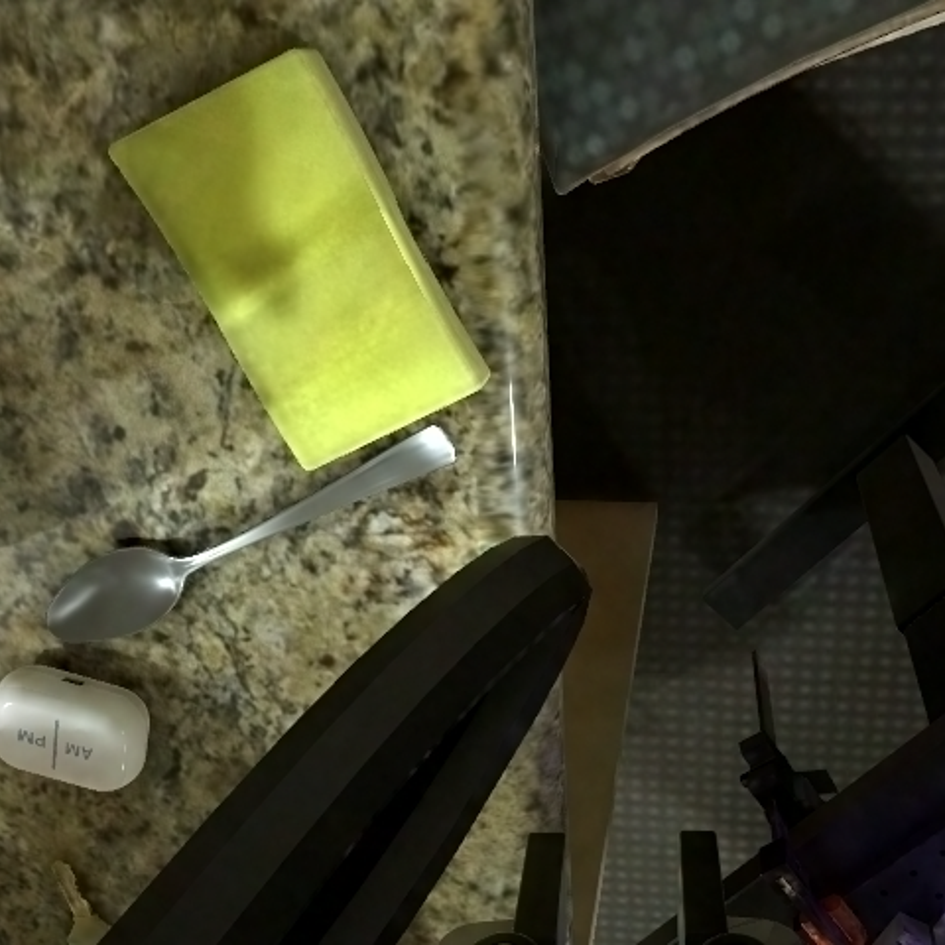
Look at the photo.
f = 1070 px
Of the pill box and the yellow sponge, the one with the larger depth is the pill box.
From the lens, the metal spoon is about 406 mm away.
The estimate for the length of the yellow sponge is 116 mm.
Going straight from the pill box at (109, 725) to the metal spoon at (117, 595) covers 50 mm.
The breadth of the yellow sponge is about 69 mm.
